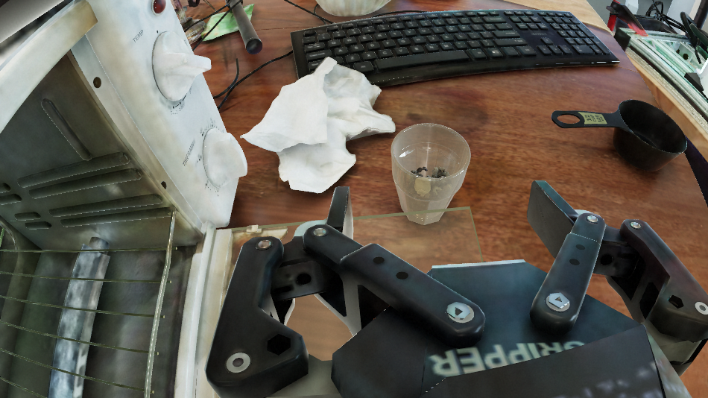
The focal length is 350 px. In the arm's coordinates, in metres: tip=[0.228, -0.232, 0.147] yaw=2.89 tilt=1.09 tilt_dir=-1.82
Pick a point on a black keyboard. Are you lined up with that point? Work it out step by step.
Black keyboard: pixel (428, 33)
Spot straight below the gripper: (429, 238)
Error right in the picture ~ 0.039 m
Error up in the picture ~ 0.296 m
Picture right, in the arm's axes = (cos(yaw), sin(yaw)) = (cos(2.89), sin(2.89)) = (-0.969, 0.249)
Picture up, in the arm's axes = (-sin(yaw), cos(yaw)) = (-0.249, -0.969)
Move = error right * picture right + error up * picture up = 0.039 * (-0.969, 0.249) + 0.296 * (-0.249, -0.969) = (-0.111, -0.277) m
New position = tip + move = (0.228, -0.232) + (-0.111, -0.277) = (0.117, -0.509) m
Length of the move = sqrt((-0.111)**2 + (-0.277)**2) = 0.298 m
Lined up (within 0.02 m)? 0.298 >= 0.02, so no
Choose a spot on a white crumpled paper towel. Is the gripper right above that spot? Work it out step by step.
White crumpled paper towel: pixel (308, 157)
Spot straight below the gripper: (429, 238)
Error right in the picture ~ -0.086 m
Error up in the picture ~ 0.087 m
Picture right, in the arm's axes = (cos(yaw), sin(yaw)) = (cos(2.89), sin(2.89)) = (-0.969, 0.249)
Picture up, in the arm's axes = (-sin(yaw), cos(yaw)) = (-0.249, -0.969)
Move = error right * picture right + error up * picture up = -0.086 * (-0.969, 0.249) + 0.087 * (-0.249, -0.969) = (0.062, -0.106) m
New position = tip + move = (0.228, -0.232) + (0.062, -0.106) = (0.290, -0.338) m
Length of the move = sqrt(0.062**2 + (-0.106)**2) = 0.123 m
Lined up (within 0.02 m)? 0.123 >= 0.02, so no
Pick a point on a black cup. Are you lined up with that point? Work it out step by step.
Black cup: pixel (642, 121)
Spot straight below the gripper: (429, 238)
Error right in the picture ~ 0.270 m
Error up in the picture ~ 0.145 m
Picture right, in the arm's axes = (cos(yaw), sin(yaw)) = (cos(2.89), sin(2.89)) = (-0.969, 0.249)
Picture up, in the arm's axes = (-sin(yaw), cos(yaw)) = (-0.249, -0.969)
Move = error right * picture right + error up * picture up = 0.270 * (-0.969, 0.249) + 0.145 * (-0.249, -0.969) = (-0.298, -0.073) m
New position = tip + move = (0.228, -0.232) + (-0.298, -0.073) = (-0.070, -0.305) m
Length of the move = sqrt((-0.298)**2 + (-0.073)**2) = 0.307 m
Lined up (within 0.02 m)? 0.307 >= 0.02, so no
